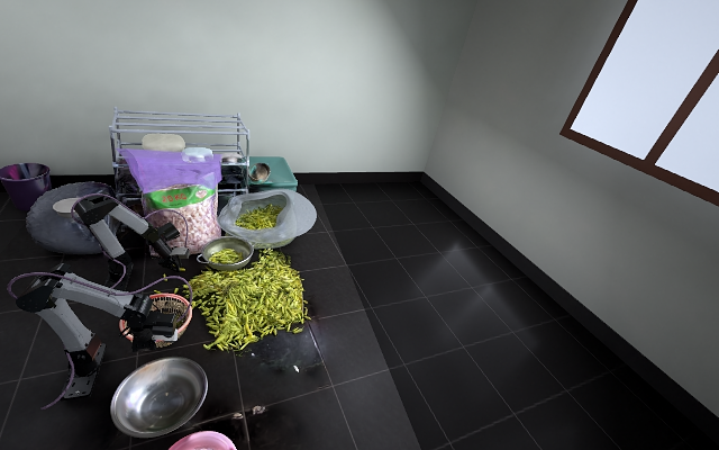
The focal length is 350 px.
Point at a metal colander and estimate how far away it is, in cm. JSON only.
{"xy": [236, 243], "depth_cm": 187.4}
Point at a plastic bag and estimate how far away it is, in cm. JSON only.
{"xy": [305, 217], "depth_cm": 193.9}
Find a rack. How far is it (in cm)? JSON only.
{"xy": [187, 132], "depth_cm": 172.8}
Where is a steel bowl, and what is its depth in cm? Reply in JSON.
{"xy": [146, 390], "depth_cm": 119.1}
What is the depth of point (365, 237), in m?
2.241
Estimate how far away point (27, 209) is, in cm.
183.3
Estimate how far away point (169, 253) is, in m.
1.611
